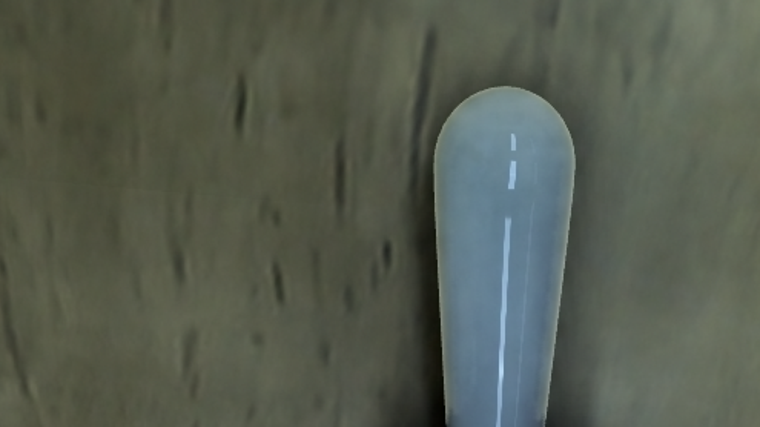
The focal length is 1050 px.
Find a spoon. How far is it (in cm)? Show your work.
Location: (484, 287)
Edge pixels: (440, 319), (556, 319)
Size in pixels = 556 − 440 = 116 px
Actual size ≈ 1.2 cm
Depth = focal length × actual size / size in pixels = 1050 × 1.2 / 116 = 10.9 cm
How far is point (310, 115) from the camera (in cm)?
10.9
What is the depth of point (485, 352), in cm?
10.3
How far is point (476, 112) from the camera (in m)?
0.097
